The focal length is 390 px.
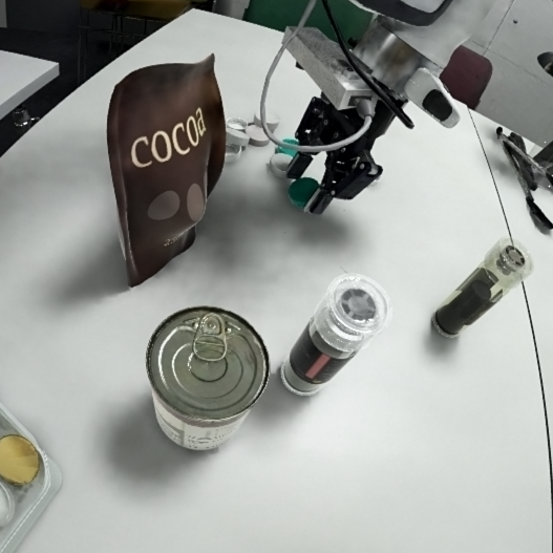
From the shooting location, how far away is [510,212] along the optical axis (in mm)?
615

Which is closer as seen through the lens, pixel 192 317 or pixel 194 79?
pixel 192 317

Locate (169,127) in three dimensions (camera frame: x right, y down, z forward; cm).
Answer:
(-8.6, -11.5, 28.7)

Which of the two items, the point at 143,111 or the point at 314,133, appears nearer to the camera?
the point at 143,111

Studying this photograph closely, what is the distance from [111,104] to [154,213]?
0.125 meters

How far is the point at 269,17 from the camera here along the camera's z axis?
125.6 cm

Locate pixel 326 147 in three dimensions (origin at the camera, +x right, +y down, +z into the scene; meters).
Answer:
(0.035, -0.090, 0.263)

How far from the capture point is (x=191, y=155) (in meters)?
0.314

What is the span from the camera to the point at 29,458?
240 mm

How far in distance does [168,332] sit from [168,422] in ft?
0.214

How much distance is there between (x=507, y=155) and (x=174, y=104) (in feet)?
2.532

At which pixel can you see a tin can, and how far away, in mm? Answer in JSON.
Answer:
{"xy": [219, 362], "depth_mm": 235}

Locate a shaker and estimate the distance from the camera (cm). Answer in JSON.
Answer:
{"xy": [471, 301], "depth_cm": 36.9}

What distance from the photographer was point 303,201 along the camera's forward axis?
468mm

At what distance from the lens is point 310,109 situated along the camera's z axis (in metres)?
0.440

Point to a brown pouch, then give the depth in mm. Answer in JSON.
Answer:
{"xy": [186, 136], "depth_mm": 305}

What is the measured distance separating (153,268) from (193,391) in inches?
7.38

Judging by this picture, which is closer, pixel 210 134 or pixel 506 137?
pixel 210 134

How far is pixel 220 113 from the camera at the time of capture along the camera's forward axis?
0.349 meters

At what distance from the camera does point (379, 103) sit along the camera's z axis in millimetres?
349
